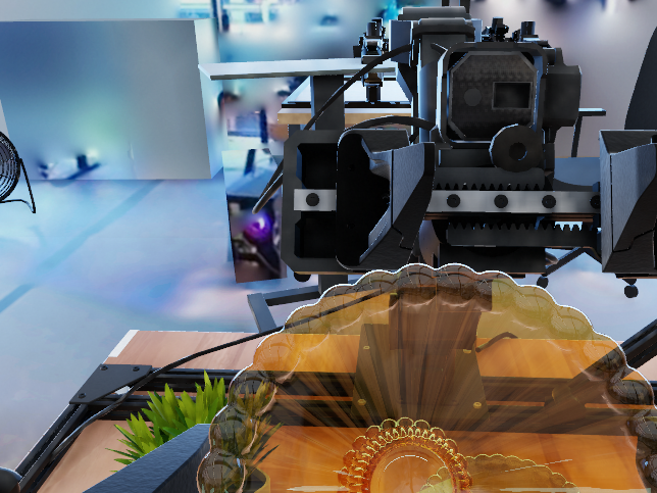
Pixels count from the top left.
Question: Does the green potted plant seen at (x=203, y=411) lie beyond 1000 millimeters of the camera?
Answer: nope

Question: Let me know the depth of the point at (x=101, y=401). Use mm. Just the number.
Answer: 651

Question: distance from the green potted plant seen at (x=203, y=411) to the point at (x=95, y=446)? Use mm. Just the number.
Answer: 240

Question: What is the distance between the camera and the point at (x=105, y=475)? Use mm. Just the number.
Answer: 576

